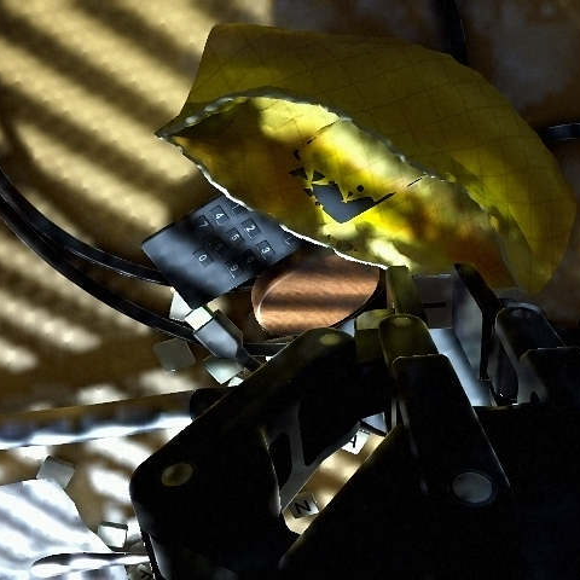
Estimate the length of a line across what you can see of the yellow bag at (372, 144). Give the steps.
Physical size ~ 19.0 cm
Endpoints: (199, 66), (570, 235)
Apparent size = sqrt((570 - 199)**2 + (235 - 66)**2) = 408 px
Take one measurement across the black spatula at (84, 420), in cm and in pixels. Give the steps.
Physical size ~ 2.0 cm
Endpoints: (83, 406), (87, 440)
Apparent size = sqrt((87 - 83)**2 + (440 - 406)**2) = 34 px
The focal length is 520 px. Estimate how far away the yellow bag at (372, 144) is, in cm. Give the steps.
Distance = focal length * physical size / apparent size = 520 * 19.0 / 408 = 24.2 cm
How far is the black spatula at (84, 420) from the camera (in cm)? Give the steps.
Distance = focal length * physical size / apparent size = 520 * 2.0 / 34 = 30.6 cm
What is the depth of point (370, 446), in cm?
35.1
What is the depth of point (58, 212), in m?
0.272
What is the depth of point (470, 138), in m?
0.235
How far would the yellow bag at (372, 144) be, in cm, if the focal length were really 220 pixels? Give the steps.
Distance = focal length * physical size / apparent size = 220 * 19.0 / 408 = 10.2 cm
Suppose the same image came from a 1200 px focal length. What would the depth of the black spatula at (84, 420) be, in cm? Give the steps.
Distance = focal length * physical size / apparent size = 1200 * 2.0 / 34 = 70.6 cm
